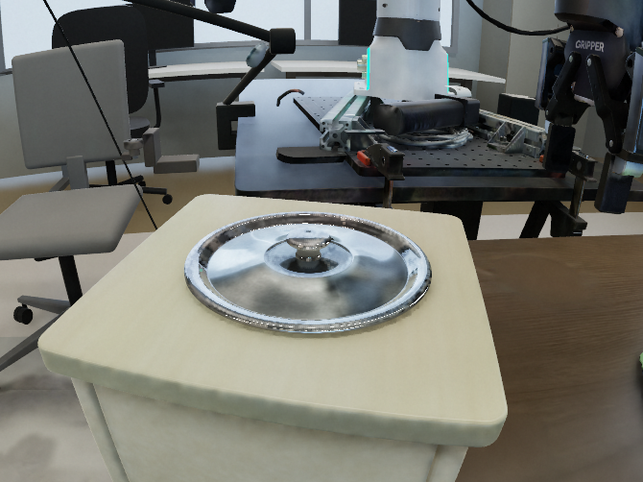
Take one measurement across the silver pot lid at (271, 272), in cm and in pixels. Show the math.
True span: about 9.5 cm
Edge pixels: (184, 272), (431, 272)
Span in pixels = 431 - 184 = 247 px
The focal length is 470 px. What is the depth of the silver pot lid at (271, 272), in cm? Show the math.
Distance from the camera = focal length * true span / span in pixels = 470 * 9.5 / 247 = 18.1 cm
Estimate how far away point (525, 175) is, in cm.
54.8
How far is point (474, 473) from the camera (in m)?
0.215
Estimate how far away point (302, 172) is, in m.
0.534
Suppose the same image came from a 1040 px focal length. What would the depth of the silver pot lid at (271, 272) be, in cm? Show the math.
Distance from the camera = focal length * true span / span in pixels = 1040 * 9.5 / 247 = 40.0 cm
